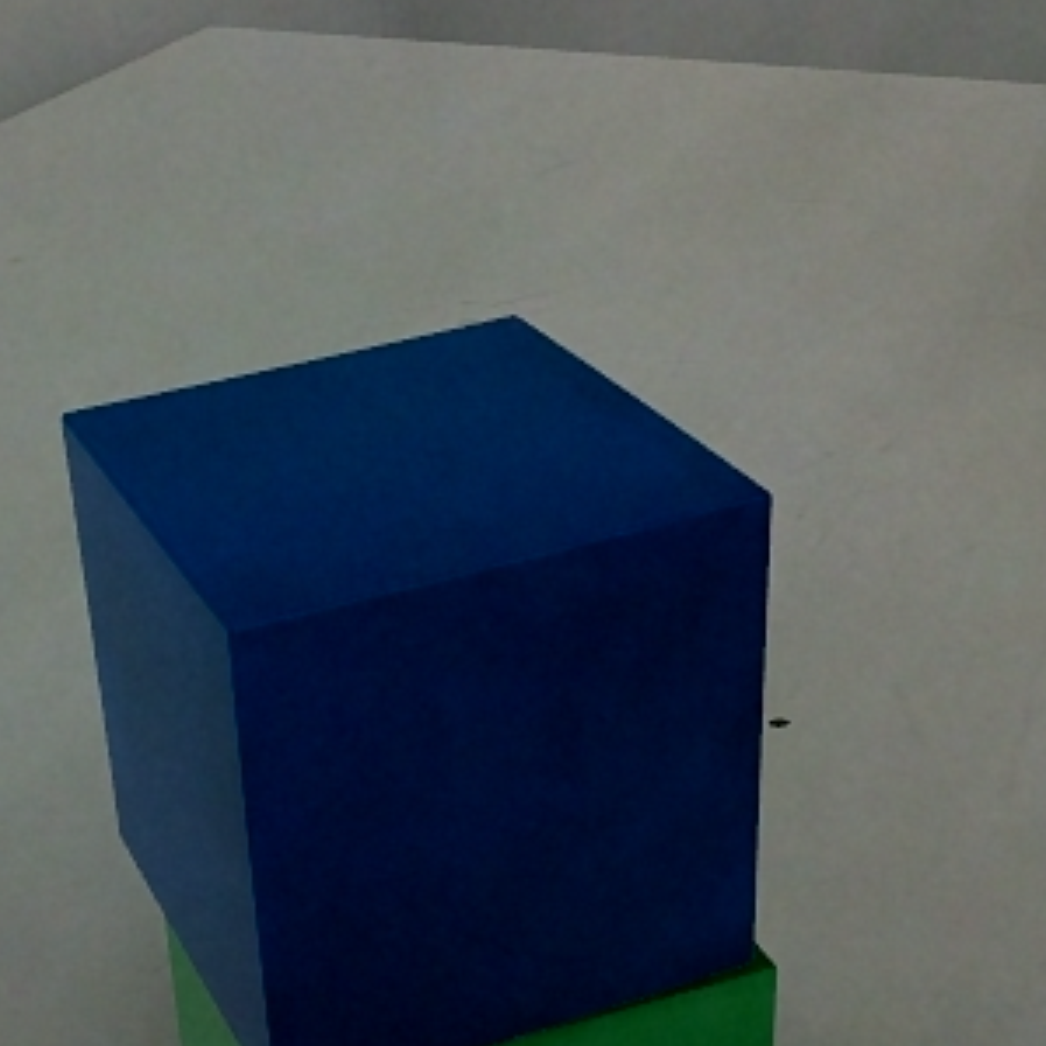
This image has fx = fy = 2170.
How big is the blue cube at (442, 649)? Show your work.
Real size ≈ 6.9 cm
Opposite edges: (376, 346), (526, 1034)
Apparent size = √((526 − 376)² + (1034 − 346)²) = 704 px
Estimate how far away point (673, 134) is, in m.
0.616
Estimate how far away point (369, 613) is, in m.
0.175
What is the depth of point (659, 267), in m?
0.523
